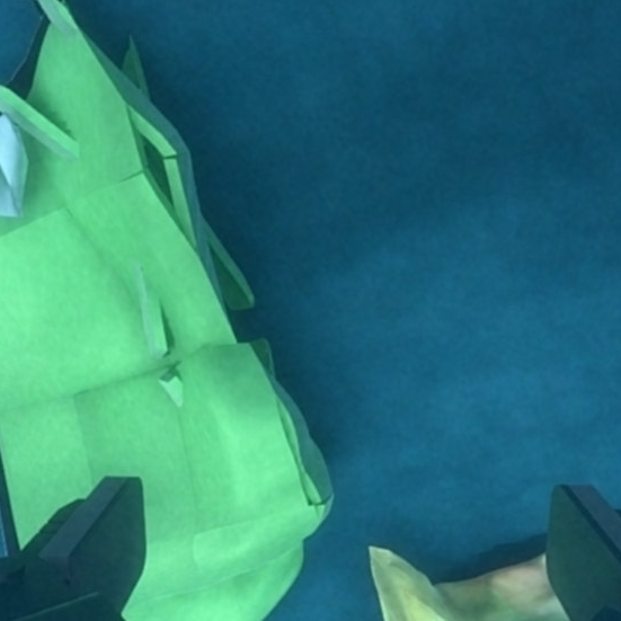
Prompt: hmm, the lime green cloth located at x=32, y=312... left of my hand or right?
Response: left

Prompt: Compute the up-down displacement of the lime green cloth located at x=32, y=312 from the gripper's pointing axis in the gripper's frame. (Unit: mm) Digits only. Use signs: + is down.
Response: -32

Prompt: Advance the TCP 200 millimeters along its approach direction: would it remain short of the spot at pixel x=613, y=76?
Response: No.

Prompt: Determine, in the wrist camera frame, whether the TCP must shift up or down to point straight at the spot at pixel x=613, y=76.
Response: up

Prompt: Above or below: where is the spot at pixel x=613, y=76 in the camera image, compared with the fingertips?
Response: Above.

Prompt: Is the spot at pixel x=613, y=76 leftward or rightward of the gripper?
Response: right

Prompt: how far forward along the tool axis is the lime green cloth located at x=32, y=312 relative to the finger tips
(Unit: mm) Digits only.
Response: 72

